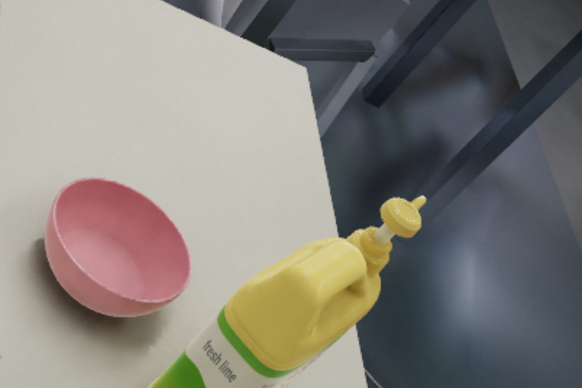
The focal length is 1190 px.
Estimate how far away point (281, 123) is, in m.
1.339
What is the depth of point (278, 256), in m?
1.186
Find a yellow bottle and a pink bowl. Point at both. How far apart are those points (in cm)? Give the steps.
Yellow bottle: pixel (226, 387), depth ~ 88.8 cm
Pink bowl: pixel (87, 243), depth ~ 104.5 cm
Difference in the image plane ~ 16.2 cm
Depth difference = 104.5 - 88.8 = 15.7 cm
Total distance = sqrt(difference in the image plane**2 + depth difference**2) = sqrt(16.2**2 + 15.7**2) = 22.6 cm
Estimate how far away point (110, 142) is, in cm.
115.5
